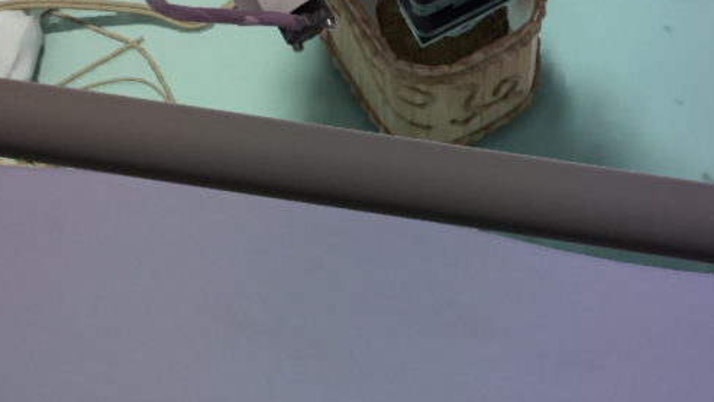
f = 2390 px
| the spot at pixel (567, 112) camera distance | 1.2 m |
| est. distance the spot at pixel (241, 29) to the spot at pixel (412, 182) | 0.7 m |
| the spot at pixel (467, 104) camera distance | 1.2 m |
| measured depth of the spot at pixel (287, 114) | 1.2 m |
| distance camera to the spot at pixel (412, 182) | 0.5 m |
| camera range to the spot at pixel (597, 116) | 1.2 m |
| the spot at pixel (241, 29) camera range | 1.2 m |
